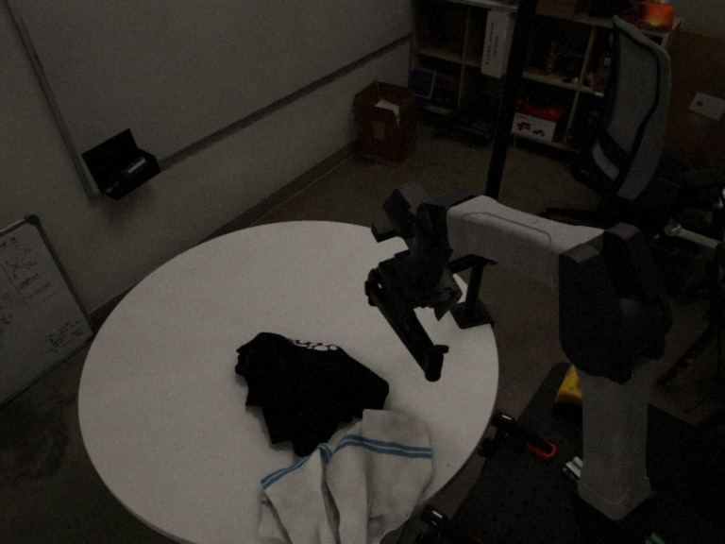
The estimated depth of the desk chair at (x=621, y=181) from the camera is 6.9 feet.
Between the white towel at (x=308, y=508) and point (x=72, y=362), the one closer to the camera is the white towel at (x=308, y=508).
Of point (x=211, y=32) and point (x=323, y=376), the one with the larger depth is point (x=211, y=32).
Between point (x=306, y=208) and point (x=517, y=354), the more distant from the lens is point (x=306, y=208).
The distance between the lens and point (x=204, y=148) is 7.4 feet.
A string stretched from the white towel at (x=308, y=508) to the desk chair at (x=621, y=181) would measure 6.0 feet.
Point (x=517, y=354) and point (x=612, y=128) sit about 3.4 feet from each other.
